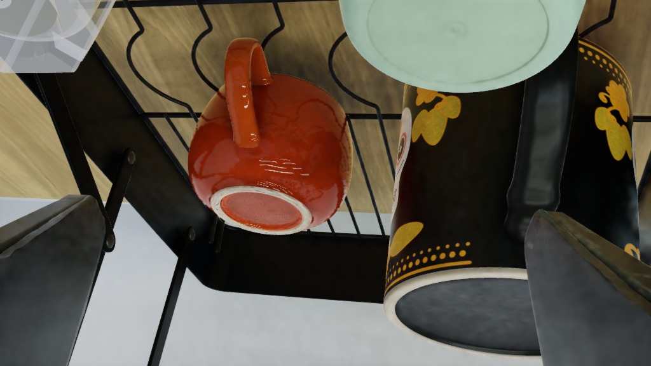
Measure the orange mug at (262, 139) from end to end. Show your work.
Actual size ≈ 8.0 cm
Edges: (200, 114), (351, 175)
Apparent size = √((351 − 200)² + (175 − 114)²) = 163 px
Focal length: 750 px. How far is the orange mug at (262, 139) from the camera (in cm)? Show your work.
Distance = focal length × actual size ÷ apparent size = 750 × 8.0 ÷ 163 = 36.8 cm
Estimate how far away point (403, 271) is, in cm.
29.4
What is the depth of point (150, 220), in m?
0.45
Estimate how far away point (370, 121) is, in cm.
44.6
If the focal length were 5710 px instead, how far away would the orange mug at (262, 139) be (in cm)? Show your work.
Distance = focal length × actual size ÷ apparent size = 5710 × 8.0 ÷ 163 = 280.2 cm
